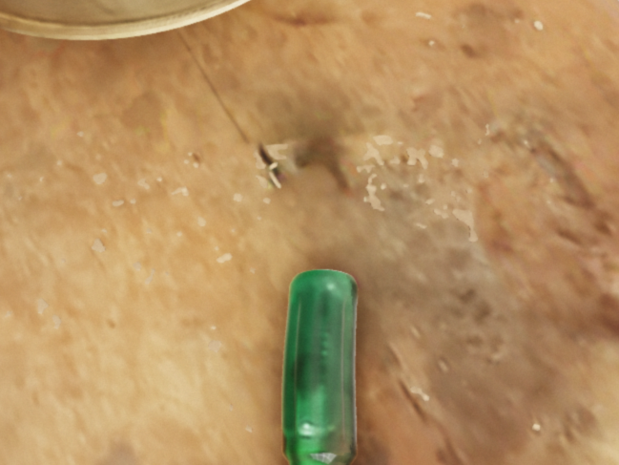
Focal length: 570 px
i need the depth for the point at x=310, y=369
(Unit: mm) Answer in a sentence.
The depth is 180 millimeters.
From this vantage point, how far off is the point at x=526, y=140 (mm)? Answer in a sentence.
The camera is 241 millimeters from the point at x=526, y=140.
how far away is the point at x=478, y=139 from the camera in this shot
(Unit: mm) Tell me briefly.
About 243 millimeters from the camera.
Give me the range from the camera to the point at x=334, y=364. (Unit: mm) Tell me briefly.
Around 181 millimeters.
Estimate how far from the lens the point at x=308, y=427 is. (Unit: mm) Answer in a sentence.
The depth is 173 millimeters.
